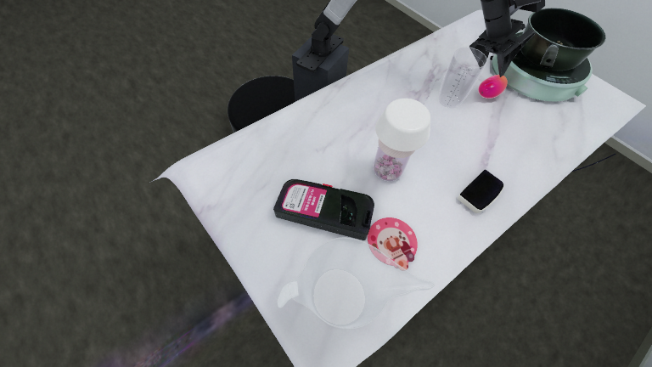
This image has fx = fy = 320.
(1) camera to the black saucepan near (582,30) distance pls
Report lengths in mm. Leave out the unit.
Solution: 965
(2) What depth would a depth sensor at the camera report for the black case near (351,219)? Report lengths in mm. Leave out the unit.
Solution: 724
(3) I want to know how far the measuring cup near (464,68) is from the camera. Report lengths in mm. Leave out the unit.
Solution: 814
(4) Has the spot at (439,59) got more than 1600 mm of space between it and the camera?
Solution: no
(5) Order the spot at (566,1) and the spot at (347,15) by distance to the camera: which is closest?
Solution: spot at (566,1)
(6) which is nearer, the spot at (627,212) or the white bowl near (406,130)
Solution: white bowl near (406,130)
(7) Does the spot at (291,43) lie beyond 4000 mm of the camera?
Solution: no
